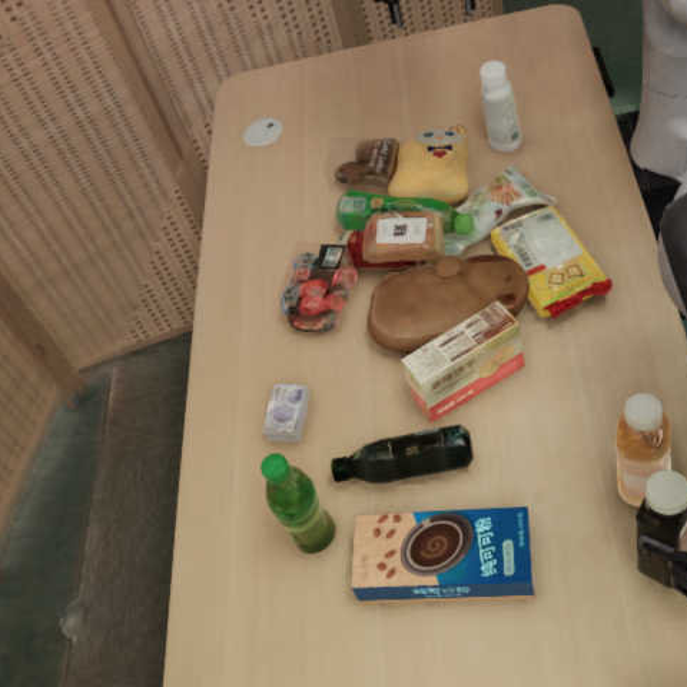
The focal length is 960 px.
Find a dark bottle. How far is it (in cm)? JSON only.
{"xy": [392, 468], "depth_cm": 119.0}
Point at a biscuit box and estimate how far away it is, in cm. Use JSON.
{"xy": [478, 345], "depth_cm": 121.0}
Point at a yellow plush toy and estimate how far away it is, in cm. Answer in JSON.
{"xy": [444, 181], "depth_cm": 145.5}
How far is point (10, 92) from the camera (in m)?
1.820
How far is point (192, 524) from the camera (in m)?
1.259
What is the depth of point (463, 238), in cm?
143.1
